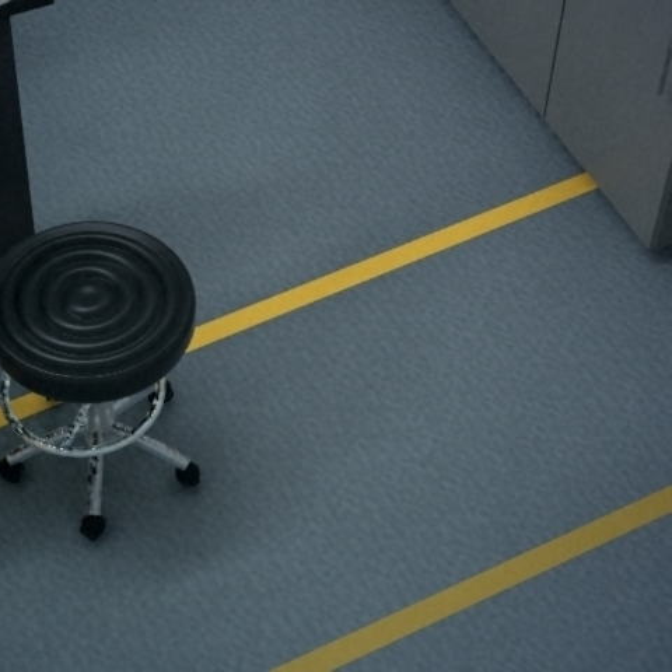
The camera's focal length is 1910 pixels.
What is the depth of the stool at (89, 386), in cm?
329.3
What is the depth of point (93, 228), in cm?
318.6
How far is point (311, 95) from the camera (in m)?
4.021
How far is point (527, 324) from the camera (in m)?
3.623
